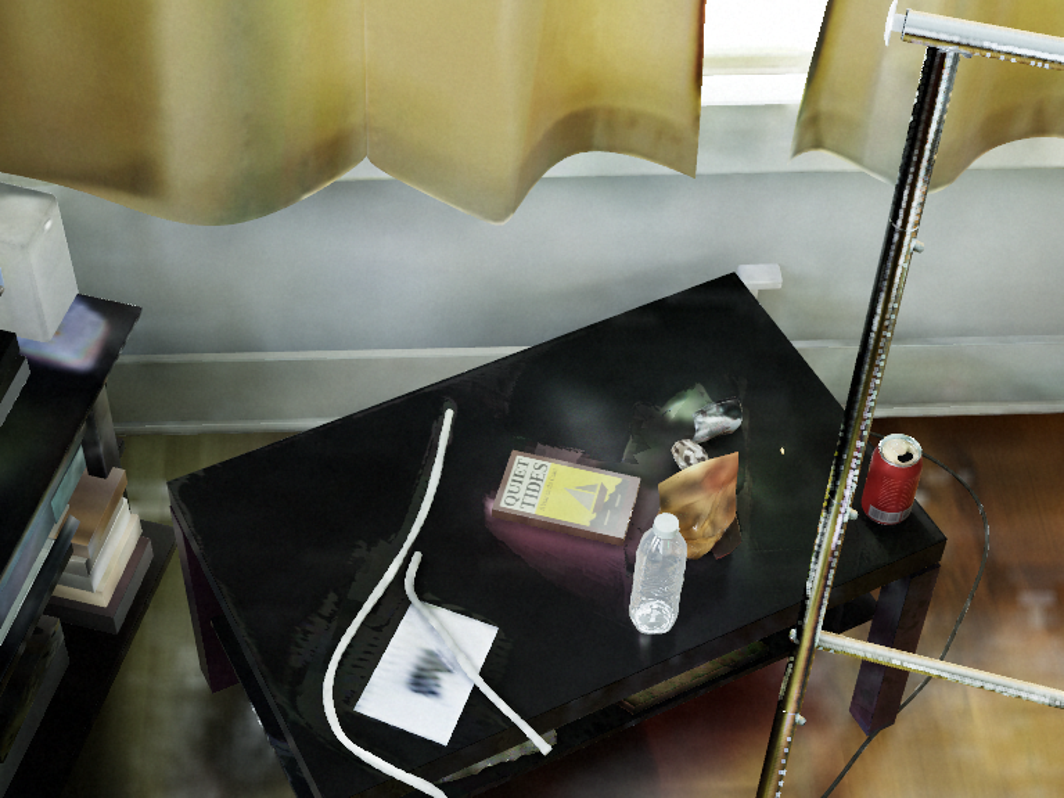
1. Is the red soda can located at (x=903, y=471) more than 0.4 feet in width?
No.
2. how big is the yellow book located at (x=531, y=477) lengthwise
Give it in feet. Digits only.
0.6
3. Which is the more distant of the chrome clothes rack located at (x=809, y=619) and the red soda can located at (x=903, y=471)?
red soda can
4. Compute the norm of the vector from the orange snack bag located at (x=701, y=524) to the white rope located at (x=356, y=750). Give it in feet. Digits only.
1.8
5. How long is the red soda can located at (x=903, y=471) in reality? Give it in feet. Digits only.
0.4
